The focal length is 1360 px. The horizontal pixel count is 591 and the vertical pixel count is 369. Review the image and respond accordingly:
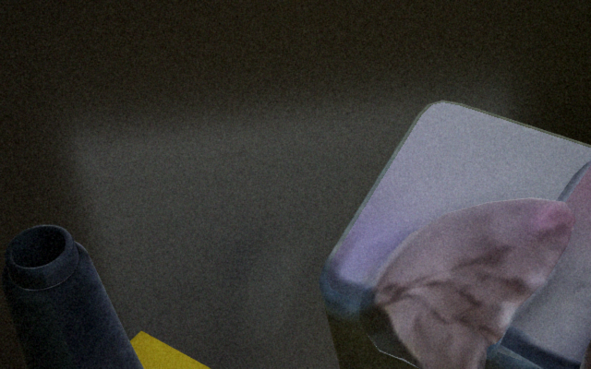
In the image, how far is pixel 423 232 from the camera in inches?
34.29

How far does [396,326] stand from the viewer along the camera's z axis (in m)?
0.820

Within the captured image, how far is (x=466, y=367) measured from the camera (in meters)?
0.794

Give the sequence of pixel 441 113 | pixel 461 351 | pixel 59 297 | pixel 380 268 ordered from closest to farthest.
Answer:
pixel 59 297
pixel 461 351
pixel 380 268
pixel 441 113

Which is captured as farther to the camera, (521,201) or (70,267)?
(521,201)

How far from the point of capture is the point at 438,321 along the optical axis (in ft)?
2.644

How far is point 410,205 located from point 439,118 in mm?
94

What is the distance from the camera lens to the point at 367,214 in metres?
0.924

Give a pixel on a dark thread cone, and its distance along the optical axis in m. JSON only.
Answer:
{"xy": [62, 280], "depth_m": 0.676}

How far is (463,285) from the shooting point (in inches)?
31.95

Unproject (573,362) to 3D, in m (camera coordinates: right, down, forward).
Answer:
(0.164, 0.105, 0.798)

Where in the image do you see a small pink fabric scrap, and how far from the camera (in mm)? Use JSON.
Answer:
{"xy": [445, 266], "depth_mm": 826}

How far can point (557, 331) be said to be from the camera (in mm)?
818

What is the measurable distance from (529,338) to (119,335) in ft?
0.836

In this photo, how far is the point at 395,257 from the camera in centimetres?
85.8

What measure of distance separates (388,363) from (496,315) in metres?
0.110

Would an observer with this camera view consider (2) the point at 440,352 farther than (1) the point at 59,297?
Yes

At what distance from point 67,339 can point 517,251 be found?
0.288m

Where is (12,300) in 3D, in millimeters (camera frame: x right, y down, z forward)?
(-142, 58, 680)
